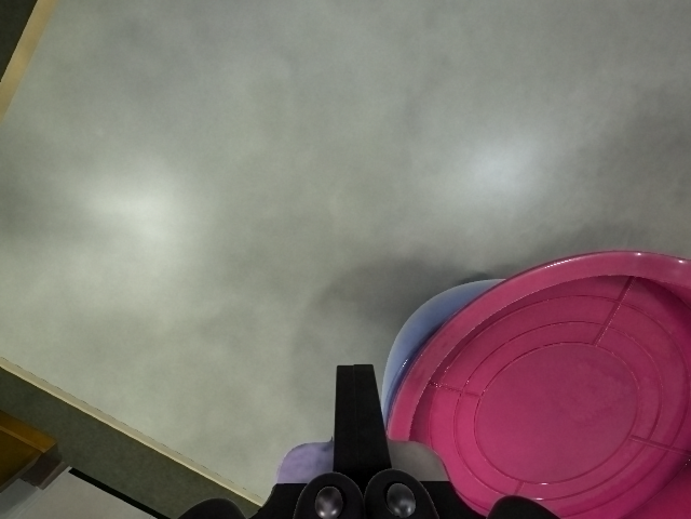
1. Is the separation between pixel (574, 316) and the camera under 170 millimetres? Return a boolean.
True
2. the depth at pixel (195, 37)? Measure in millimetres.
162 millimetres.
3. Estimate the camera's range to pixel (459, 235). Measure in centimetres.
18.9 centimetres.
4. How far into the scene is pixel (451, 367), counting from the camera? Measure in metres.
0.124 metres.
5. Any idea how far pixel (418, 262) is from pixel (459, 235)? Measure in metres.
0.035 metres.
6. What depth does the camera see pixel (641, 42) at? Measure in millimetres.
167 millimetres.
